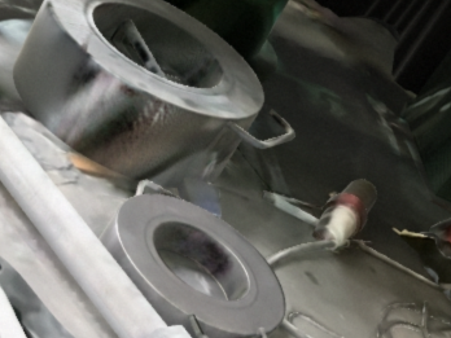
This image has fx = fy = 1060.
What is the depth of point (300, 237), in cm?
179.9
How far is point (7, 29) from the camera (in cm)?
190.2
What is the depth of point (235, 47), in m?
2.178
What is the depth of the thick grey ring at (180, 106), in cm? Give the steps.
Real size: about 42.5 cm
Endpoints: (28, 31), (264, 148)
Apparent size = sqrt((264 - 28)^2 + (148 - 31)^2) = 263 px
Distance = focal length * real size / apparent size = 1060 * 42.5 / 263 = 171.3 cm
